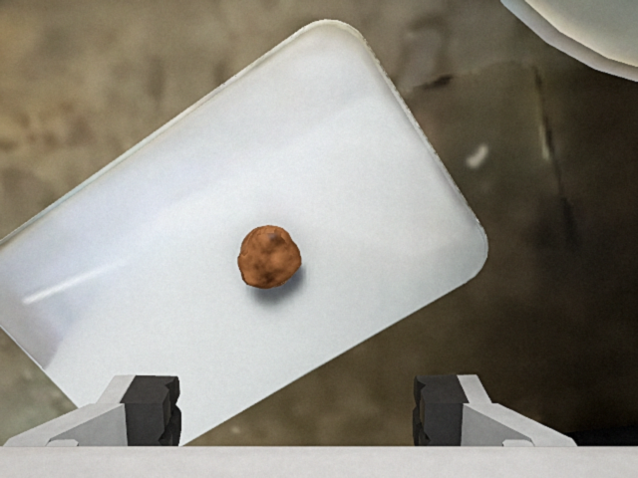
In the wrist camera, up or down from the end effector centerline, how far is pixel (442, 189)? Up by 1.2 inches
pointing line of jaws within 2 inches of pixel (63, 274) No
How far to go forward till I'm level with pixel (442, 189)? About 4.6 inches
Is pixel (442, 189) on the left or right of the gripper as seen in the photo? Right
Left or right: which way must the jaws travel to line up with pixel (45, 337)? Left
If the gripper moves 6 inches in the direction it points, is it still short of pixel (45, 337), or not? No
